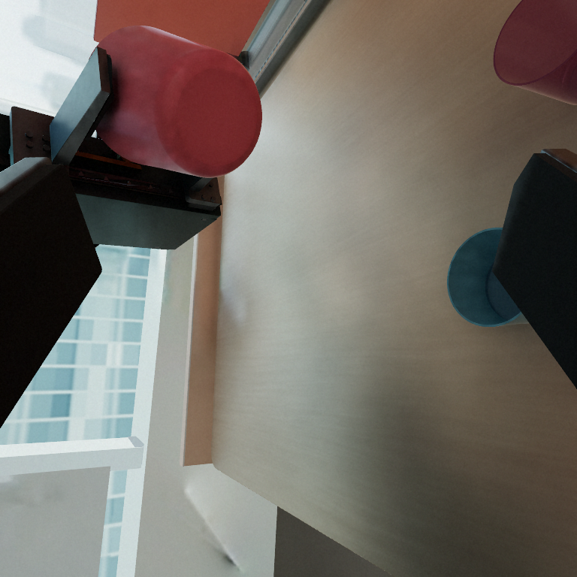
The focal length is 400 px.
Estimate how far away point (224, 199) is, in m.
1.163
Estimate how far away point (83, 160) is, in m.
0.253
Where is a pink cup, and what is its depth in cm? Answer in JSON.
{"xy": [173, 91], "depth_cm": 17.0}
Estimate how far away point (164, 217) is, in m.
0.304
